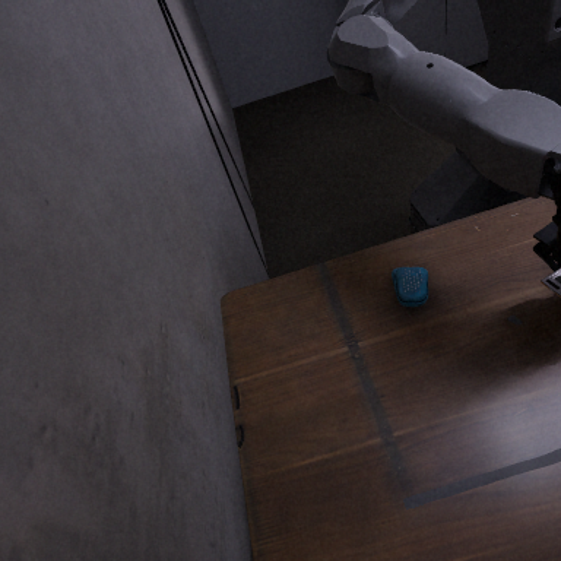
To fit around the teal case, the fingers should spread 5.9 cm.
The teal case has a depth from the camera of 84.4 cm.
